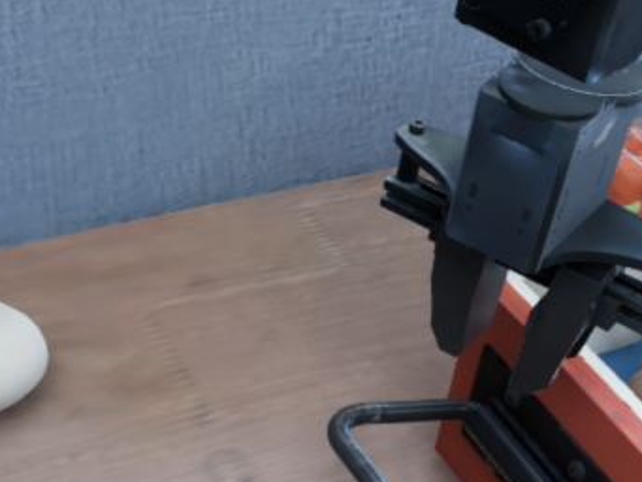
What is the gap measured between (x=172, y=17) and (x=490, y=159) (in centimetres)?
27.2

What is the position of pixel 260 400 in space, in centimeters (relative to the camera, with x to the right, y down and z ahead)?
(-2.5, 6.6, 53.9)

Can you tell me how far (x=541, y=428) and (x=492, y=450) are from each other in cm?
2.1

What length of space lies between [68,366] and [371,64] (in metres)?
0.23

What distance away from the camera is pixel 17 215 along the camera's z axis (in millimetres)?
601

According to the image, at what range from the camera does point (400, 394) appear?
0.55 m

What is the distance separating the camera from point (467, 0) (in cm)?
36.0

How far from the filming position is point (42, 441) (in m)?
0.50

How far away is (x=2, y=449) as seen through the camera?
496mm

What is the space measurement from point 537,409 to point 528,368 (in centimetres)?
5.6

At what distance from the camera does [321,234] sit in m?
0.65

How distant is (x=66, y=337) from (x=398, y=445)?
0.15 metres

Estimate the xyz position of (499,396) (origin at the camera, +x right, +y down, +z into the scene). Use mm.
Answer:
(65, 56, 476)

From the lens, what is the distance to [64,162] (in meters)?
0.60

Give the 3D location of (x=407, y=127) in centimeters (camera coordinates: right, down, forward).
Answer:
(2.6, -3.4, 40.6)

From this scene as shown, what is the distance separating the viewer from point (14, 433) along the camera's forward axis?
504mm

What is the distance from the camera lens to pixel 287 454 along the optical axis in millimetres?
514
